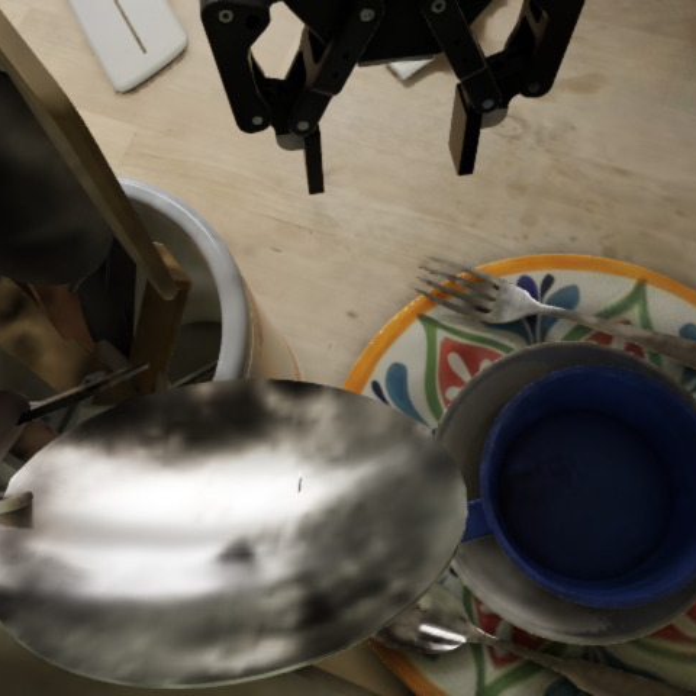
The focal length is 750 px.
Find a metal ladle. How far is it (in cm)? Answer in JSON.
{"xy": [184, 538], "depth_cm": 15.8}
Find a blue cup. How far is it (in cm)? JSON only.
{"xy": [606, 509], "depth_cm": 38.1}
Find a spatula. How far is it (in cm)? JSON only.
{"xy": [118, 68], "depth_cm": 53.1}
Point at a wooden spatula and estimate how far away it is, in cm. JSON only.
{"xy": [160, 276], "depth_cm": 23.2}
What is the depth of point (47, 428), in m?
0.254
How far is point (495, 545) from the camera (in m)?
0.393
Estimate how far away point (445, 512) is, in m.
0.143
